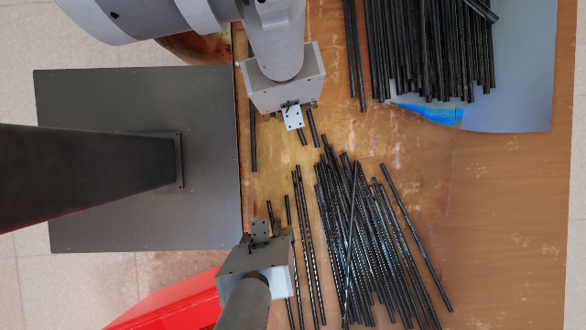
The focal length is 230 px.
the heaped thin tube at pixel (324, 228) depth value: 48.8 centimeters.
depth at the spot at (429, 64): 45.4 centimeters.
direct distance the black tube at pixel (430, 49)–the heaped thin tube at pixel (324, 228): 41.2 centimeters.
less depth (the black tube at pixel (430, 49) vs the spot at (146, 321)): The black tube at pixel (430, 49).
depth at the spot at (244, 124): 48.2 centimeters.
